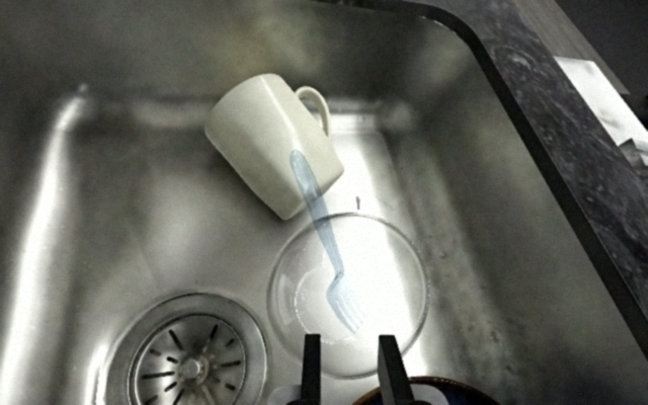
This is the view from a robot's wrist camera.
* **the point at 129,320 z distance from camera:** 9.8 inches
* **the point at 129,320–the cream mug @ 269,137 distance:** 7.2 inches
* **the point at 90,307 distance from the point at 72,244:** 2.1 inches
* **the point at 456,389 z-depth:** 10.1 inches
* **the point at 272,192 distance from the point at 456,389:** 8.7 inches
